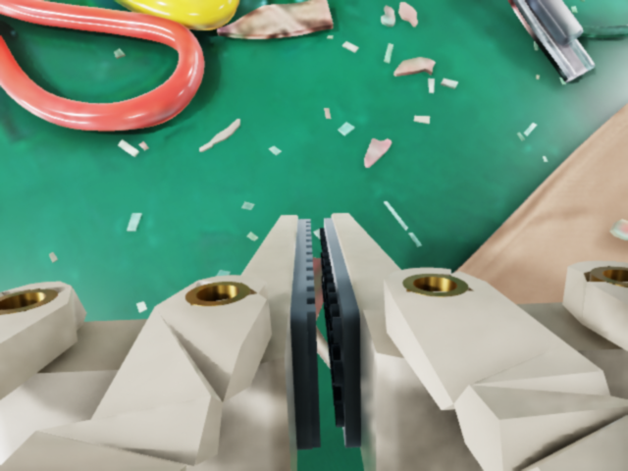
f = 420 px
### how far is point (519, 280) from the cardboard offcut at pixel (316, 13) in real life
136 mm or so.

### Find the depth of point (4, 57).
Roughly 168 mm.

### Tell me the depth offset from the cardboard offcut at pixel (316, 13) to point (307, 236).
My estimate is -97 mm.

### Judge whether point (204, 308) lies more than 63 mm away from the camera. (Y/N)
N.

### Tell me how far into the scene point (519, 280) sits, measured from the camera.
The depth is 149 mm.

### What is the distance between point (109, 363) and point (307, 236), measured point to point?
About 51 mm apart.

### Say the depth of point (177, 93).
Around 162 mm.

